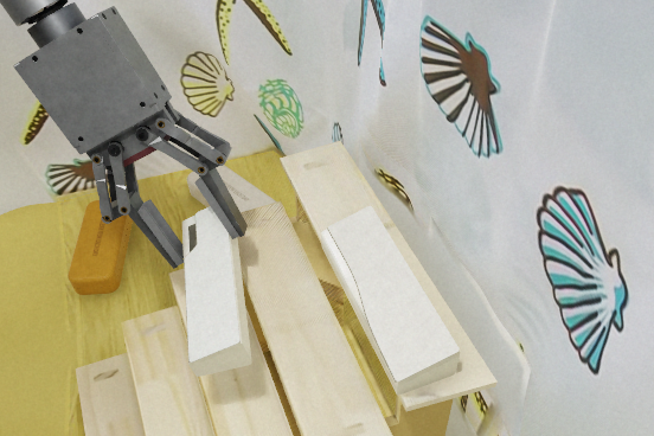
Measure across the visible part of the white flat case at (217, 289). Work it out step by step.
Real span ~ 4.9 cm
Edges: (184, 293), (242, 287)
Span in pixels = sqrt((242 - 184)**2 + (293 - 287)**2) = 58 px
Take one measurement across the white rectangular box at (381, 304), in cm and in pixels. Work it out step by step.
Real span ~ 5.6 cm
Edges: (357, 317), (420, 285)
Span in pixels = sqrt((420 - 357)**2 + (317 - 285)**2) = 71 px
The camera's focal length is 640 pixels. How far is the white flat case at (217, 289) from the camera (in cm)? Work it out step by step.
Distance = focal length * real span / span in pixels = 640 * 4.9 / 58 = 54.1 cm
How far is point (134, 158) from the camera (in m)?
0.528
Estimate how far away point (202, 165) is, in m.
0.524
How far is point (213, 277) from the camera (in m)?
0.540
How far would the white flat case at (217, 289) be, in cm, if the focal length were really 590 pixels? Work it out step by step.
Distance = focal length * real span / span in pixels = 590 * 4.9 / 58 = 49.8 cm
